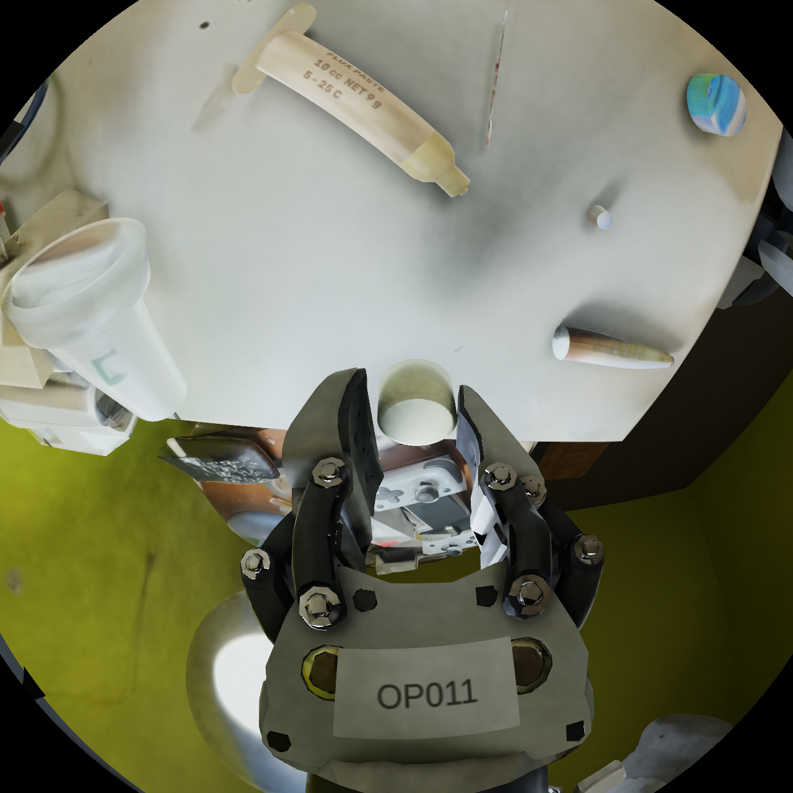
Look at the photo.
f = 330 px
The tapered tube @ (x=622, y=353) appears at a camera distance of 0.144 metres.
The side-to-side move that centers the gripper on the beige flux syringe @ (x=283, y=62) is 0.042 metres to the left.
Right now, the dark shiny pouch @ (x=233, y=465) is 0.179 metres from the gripper tips.
To be level with the beige flux syringe @ (x=283, y=62), the gripper must still advance 0.019 metres.
In this image, the tapered tube @ (x=622, y=353) sits on the gripper's right.
